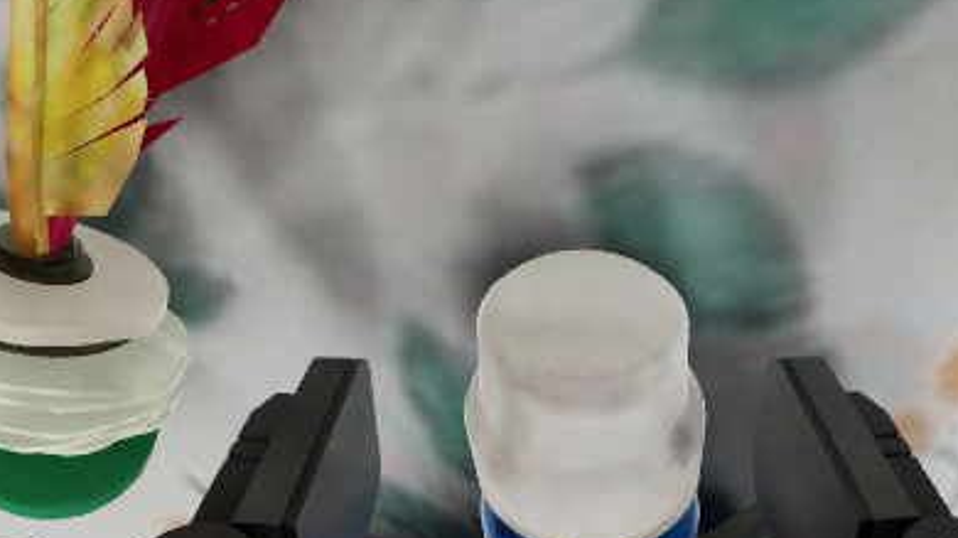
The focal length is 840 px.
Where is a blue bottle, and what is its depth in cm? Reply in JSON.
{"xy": [578, 450], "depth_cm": 10.2}
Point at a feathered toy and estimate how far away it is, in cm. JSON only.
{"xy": [62, 386], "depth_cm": 8.7}
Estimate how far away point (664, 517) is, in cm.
11.3
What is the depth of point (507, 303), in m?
0.106
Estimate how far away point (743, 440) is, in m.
0.151
